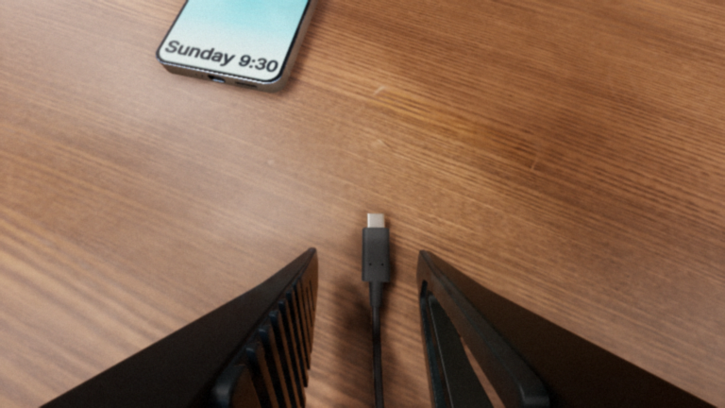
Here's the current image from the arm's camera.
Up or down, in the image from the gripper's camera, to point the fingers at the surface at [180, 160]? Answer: The gripper should go up.
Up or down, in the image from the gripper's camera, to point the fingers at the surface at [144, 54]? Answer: The gripper should go up.
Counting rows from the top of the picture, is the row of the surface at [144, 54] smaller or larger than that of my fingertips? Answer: The row number is smaller for the surface at [144, 54].
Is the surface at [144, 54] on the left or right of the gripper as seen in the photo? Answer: That's left.
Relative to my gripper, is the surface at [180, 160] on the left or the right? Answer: The answer is left.
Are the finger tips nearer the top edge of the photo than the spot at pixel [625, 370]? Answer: Yep.
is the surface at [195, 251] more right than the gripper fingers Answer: nope
